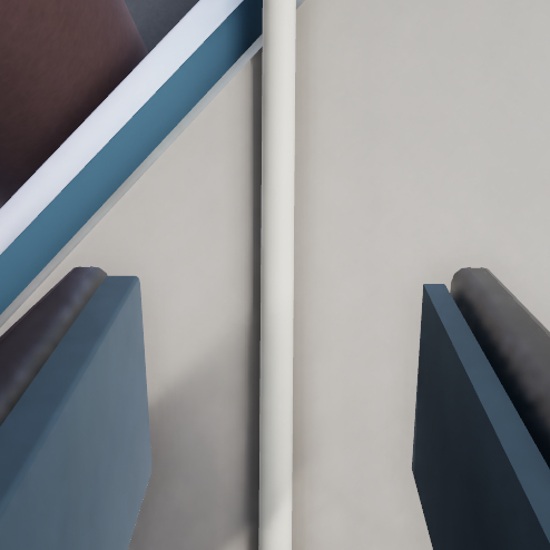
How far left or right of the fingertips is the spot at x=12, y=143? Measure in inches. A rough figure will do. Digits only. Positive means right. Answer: -6
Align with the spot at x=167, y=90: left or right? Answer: left
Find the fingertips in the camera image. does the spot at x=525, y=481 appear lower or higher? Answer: lower
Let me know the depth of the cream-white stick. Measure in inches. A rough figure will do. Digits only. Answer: 4
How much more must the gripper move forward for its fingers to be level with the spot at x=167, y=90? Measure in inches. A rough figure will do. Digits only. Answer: 2
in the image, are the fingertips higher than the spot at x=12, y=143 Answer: no
